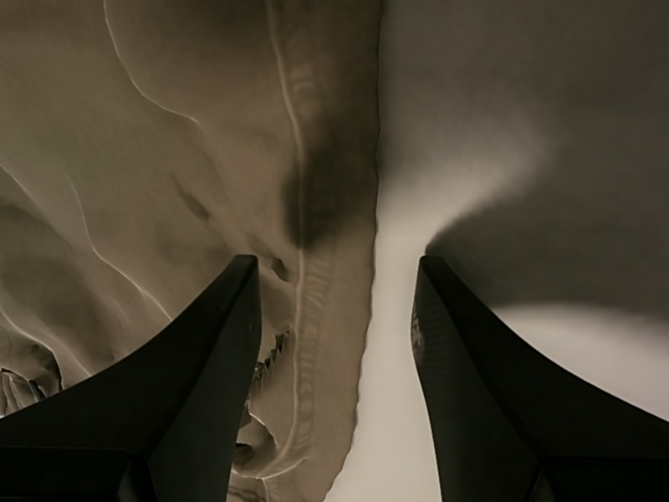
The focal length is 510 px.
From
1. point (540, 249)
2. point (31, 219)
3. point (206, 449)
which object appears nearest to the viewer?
point (206, 449)

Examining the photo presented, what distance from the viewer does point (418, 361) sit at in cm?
11.6

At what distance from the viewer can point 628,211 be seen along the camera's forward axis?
9.4 cm

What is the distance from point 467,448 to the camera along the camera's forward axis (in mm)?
80

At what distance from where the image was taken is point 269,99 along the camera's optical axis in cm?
11.2

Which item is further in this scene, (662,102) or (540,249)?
(540,249)

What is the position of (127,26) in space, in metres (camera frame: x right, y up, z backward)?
(-0.040, 0.043, -0.099)

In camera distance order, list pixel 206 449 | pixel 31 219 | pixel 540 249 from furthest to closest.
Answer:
pixel 31 219
pixel 540 249
pixel 206 449

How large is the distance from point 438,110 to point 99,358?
17.2cm

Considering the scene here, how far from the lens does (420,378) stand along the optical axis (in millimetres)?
115

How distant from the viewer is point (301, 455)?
17.9cm

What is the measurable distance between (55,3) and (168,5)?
4.5cm

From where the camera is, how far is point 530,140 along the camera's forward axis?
0.096 m

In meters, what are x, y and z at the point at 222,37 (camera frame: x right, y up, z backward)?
(-0.021, 0.040, -0.095)

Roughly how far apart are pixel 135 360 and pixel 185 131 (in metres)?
0.073

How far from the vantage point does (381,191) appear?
11.9 centimetres

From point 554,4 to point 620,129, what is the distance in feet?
0.079

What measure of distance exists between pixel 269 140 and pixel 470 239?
0.052 meters

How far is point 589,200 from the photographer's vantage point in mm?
97

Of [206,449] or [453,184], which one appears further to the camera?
[453,184]

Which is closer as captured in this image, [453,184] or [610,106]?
[610,106]

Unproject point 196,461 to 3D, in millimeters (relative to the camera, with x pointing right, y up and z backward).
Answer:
(-20, -30, -73)

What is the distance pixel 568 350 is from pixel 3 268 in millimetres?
197
